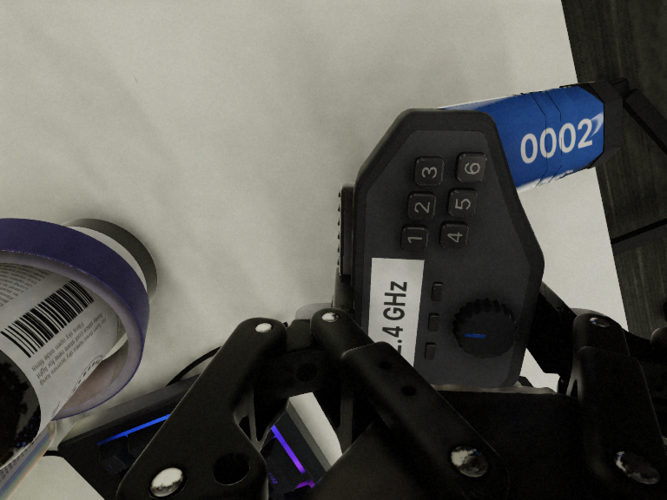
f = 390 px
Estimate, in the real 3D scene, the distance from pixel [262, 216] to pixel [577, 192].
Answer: 0.154m
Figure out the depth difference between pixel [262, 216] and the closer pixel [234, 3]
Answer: 0.035m
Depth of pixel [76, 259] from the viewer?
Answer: 0.140m
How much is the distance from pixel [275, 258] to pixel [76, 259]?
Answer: 0.089m
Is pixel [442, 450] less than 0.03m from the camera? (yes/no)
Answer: no
